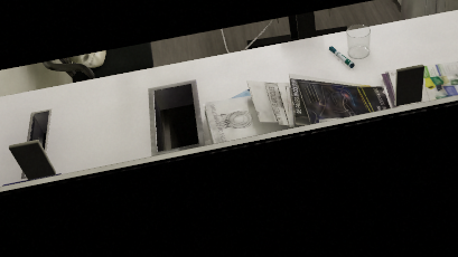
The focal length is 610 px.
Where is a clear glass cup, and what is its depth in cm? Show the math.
Position in the image: (360, 34)
Edges: (358, 24), (358, 59)
Size in pixels = 59 - 24 = 35 px
Real size ≈ 11.9 cm
Depth = focal length * real size / size in pixels = 610 * 11.9 / 35 = 207.4 cm
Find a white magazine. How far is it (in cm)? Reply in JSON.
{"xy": [274, 95], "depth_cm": 185.5}
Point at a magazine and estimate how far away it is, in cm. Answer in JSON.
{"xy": [283, 95], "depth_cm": 184.3}
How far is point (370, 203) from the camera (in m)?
1.987
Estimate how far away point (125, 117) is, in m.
1.989
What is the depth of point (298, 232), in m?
2.025
